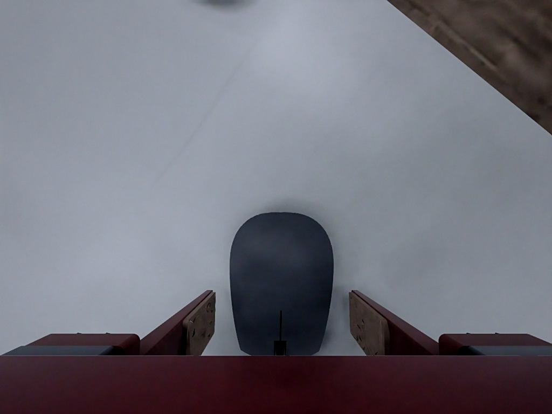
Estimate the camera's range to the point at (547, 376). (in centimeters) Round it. Roughly 4 centimeters.
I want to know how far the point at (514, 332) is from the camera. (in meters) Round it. Roughly 0.14 meters.
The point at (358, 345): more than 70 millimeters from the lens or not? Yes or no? Yes.
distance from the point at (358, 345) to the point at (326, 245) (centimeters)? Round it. Roughly 8 centimeters.
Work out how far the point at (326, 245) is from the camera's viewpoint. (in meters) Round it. Roughly 0.13 meters.
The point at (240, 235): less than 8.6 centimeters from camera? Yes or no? No.
